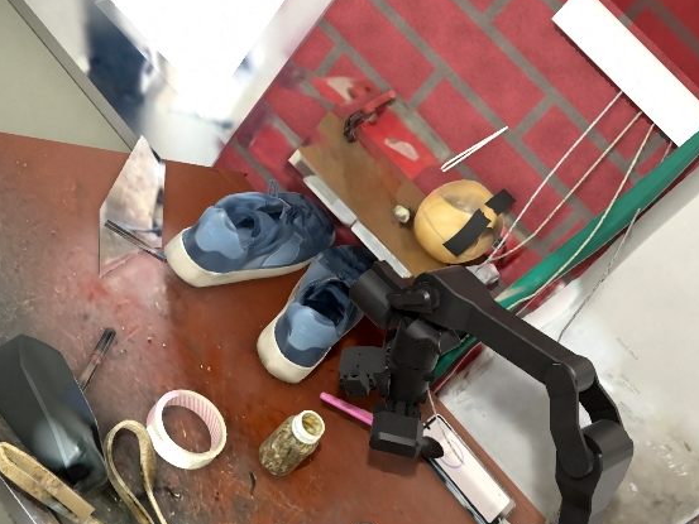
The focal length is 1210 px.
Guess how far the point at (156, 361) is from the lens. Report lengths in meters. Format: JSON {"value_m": 1.47}
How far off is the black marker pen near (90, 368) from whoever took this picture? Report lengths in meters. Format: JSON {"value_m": 1.39}
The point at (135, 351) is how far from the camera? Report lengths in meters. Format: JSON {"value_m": 1.46}
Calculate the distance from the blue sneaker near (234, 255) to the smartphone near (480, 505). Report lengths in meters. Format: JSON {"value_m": 0.47}
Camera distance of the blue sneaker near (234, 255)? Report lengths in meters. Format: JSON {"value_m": 1.55}
